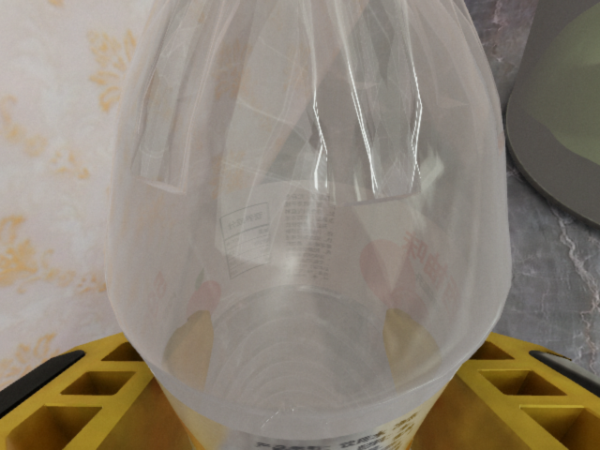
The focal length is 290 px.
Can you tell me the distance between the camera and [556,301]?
0.201 m

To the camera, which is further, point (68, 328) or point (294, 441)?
point (68, 328)

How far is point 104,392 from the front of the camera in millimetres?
58

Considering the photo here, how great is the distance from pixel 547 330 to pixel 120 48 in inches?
12.81

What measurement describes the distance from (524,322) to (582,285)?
42 mm

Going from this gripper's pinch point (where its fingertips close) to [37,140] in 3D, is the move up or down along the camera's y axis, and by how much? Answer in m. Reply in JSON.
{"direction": "up", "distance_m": 0.079}

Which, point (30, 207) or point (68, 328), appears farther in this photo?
point (68, 328)

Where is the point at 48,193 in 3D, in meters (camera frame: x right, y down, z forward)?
(-0.159, -0.020, 0.167)

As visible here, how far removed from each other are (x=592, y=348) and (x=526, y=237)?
0.074 m

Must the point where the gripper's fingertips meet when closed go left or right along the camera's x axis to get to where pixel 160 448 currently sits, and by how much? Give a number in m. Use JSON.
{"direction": "left", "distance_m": 0.027}

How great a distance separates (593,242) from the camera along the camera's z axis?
0.208 metres

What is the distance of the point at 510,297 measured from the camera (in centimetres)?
20.9

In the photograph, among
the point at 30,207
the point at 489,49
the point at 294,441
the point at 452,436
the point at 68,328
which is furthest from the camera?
the point at 489,49

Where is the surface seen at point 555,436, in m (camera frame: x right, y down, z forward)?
(0.043, 0.036, 0.053)

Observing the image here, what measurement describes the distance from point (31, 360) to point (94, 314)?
46mm

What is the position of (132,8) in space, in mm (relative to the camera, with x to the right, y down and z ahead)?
(-106, -135, 171)

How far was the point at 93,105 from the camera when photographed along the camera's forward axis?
171mm

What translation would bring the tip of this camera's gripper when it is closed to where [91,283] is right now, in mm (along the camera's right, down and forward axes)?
(-160, 16, 108)

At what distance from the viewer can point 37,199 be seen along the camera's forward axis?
163 millimetres

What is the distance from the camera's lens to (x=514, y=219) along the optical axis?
0.745 feet

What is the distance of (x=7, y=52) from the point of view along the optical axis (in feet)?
0.437

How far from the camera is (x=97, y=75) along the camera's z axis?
0.550ft

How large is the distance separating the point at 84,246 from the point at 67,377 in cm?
18.2

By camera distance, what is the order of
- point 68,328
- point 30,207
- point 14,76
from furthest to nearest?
point 68,328
point 30,207
point 14,76

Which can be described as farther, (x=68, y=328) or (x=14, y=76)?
(x=68, y=328)

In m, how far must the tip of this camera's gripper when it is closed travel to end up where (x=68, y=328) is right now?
0.212
